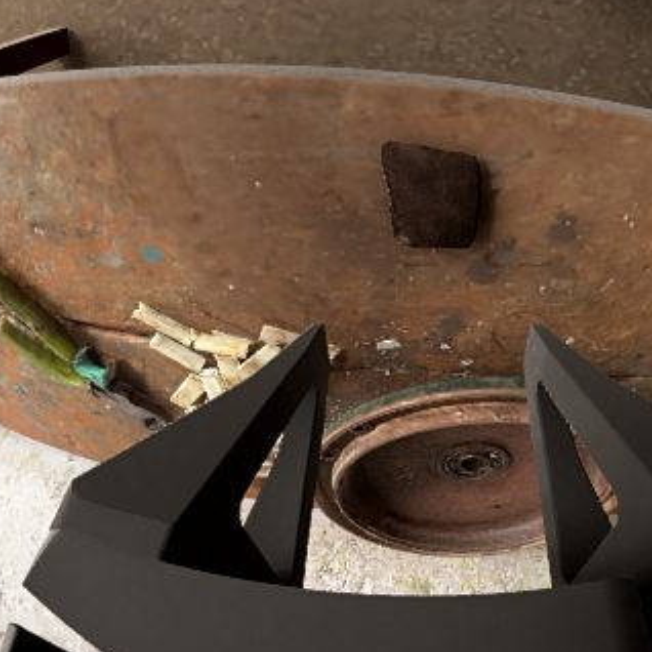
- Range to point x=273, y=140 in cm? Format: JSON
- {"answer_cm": 17.8}
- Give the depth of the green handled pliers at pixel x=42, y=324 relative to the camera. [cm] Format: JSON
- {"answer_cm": 27.7}
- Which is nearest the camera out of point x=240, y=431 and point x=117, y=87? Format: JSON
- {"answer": "point x=240, y=431"}
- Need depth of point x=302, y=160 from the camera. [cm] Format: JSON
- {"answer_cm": 18.2}
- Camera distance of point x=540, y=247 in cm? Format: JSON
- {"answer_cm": 18.8}
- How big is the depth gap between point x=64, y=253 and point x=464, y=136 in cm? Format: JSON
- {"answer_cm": 9.0}
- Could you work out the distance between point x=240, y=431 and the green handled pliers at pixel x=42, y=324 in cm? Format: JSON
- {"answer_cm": 27.0}
